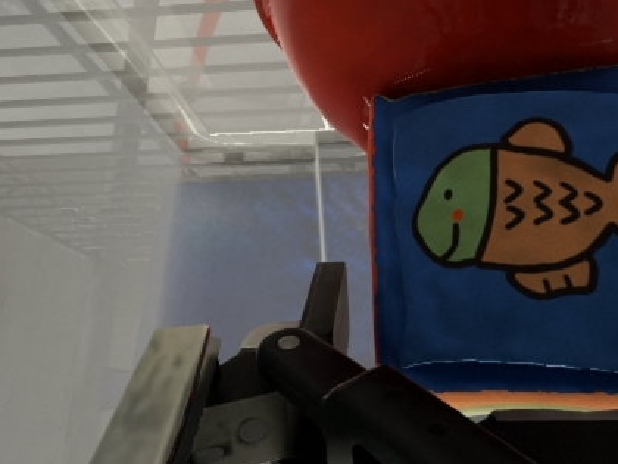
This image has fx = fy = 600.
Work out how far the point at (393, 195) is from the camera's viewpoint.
I'd estimate 14.4 cm.
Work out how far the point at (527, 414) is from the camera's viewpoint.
I'd estimate 9.4 cm.
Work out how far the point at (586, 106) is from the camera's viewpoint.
I'd estimate 13.1 cm.
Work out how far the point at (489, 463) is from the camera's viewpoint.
I'd estimate 7.7 cm.
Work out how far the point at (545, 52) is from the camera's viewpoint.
I'd estimate 13.9 cm.
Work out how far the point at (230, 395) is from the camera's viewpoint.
I'd estimate 11.1 cm.
